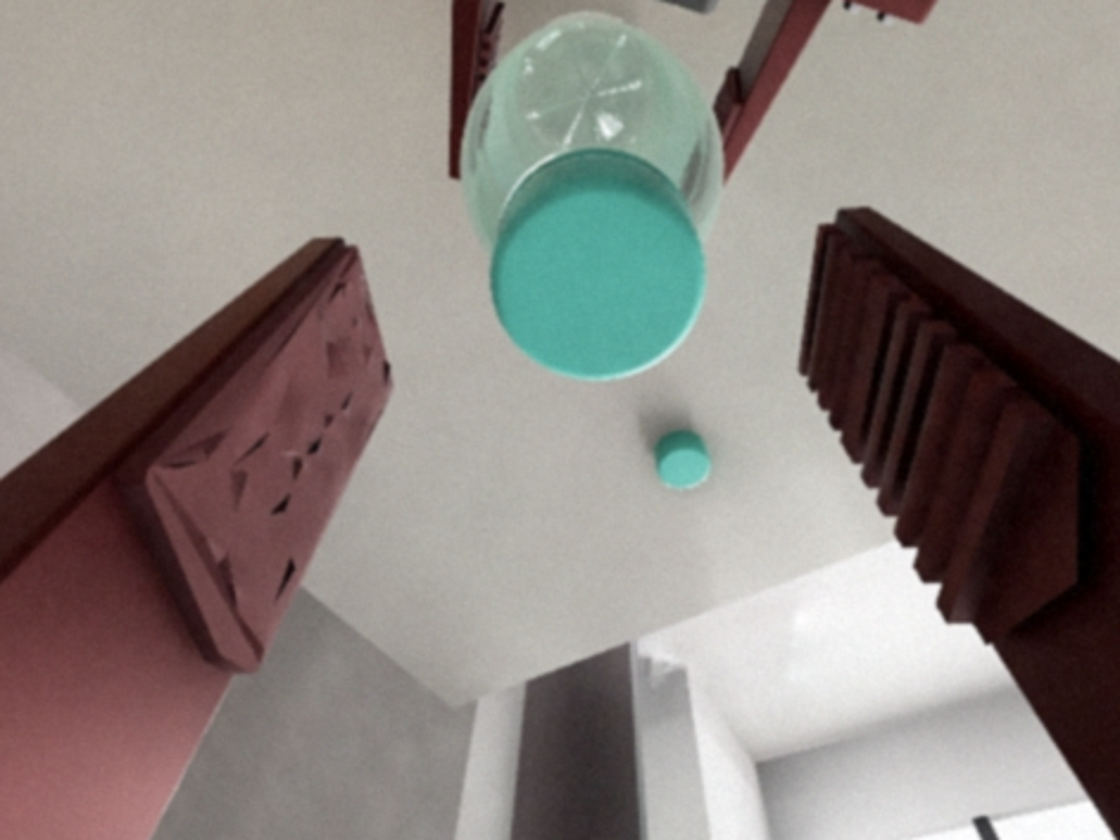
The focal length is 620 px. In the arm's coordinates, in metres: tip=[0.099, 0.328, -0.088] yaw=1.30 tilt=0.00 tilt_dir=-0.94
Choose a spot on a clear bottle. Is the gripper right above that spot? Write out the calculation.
Clear bottle: at (652, 101)
Where the gripper would land: (591, 277)
Offset right in the image: about 0.012 m
Offset up in the image: about 0.017 m
Image right, in the arm's axes = (cos(yaw), sin(yaw)) = (cos(1.30), sin(1.30)) = (0.267, 0.964)
Image up, in the arm's axes = (-sin(yaw), cos(yaw)) = (-0.964, 0.267)
Move = offset right * image right + offset up * image up = 0.012 * (0.267, 0.964) + 0.017 * (-0.964, 0.267) = (-0.013, 0.016) m
New position = tip + move = (0.099, 0.328) + (-0.013, 0.016) = (0.086, 0.344) m
Length of the move = sqrt((-0.013)^2 + 0.016^2) = 0.021 m
Lined up (within 0.02 m)? 0.021 >= 0.02, so no
